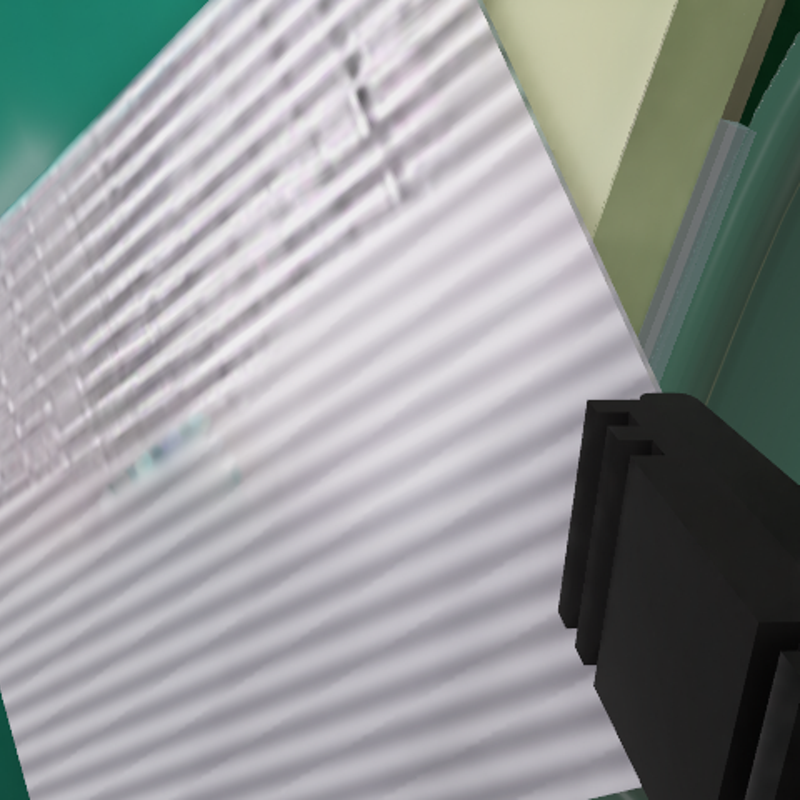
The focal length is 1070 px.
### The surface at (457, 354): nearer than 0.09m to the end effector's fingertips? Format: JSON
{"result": true}

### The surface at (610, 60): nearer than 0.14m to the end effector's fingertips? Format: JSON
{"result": true}

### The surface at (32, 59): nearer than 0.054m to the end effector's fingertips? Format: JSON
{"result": false}

